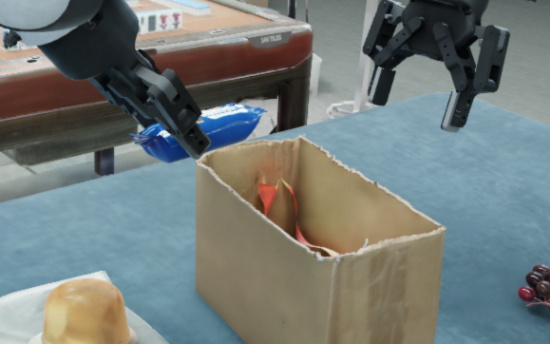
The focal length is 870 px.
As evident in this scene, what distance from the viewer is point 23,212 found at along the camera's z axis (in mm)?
1069

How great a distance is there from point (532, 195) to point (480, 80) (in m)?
0.50

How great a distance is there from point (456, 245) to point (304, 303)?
1.285ft

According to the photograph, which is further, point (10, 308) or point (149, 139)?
point (10, 308)

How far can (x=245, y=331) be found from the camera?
2.810ft

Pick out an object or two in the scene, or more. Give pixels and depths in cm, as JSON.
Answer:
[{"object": "orange jelly cup", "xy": [67, 334], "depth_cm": 70.9}, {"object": "brown cardboard box", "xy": [241, 258], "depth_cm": 83.6}]

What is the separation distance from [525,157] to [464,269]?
1.336ft

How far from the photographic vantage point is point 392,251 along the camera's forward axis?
2.446 ft

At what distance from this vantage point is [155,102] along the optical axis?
0.66m

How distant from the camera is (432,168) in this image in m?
1.31

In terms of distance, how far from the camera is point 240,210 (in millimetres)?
810

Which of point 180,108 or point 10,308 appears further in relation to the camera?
point 10,308

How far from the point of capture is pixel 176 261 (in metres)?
0.99

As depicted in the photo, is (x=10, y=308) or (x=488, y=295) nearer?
(x=10, y=308)

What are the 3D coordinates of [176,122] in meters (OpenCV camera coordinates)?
(-0.077, -0.039, 0.670)

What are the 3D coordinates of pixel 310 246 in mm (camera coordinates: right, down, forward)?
(38, 81, 962)

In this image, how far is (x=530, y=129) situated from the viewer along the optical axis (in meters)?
1.50

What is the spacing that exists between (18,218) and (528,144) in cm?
82.3
